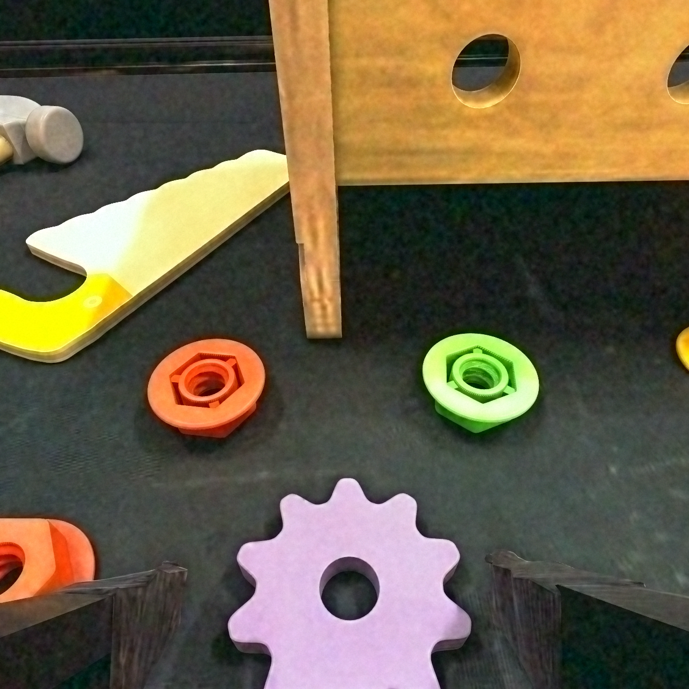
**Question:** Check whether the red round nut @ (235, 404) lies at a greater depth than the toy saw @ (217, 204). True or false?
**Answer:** false

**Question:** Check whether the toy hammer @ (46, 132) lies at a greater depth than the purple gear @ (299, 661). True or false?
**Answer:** true

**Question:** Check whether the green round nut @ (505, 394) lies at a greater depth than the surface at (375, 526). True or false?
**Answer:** true

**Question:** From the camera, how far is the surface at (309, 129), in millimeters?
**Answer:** Approximately 124 mm.

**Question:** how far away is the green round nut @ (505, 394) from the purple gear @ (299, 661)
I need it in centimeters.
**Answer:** I'd say 8.8 cm.

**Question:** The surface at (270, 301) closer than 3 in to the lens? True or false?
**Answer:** false

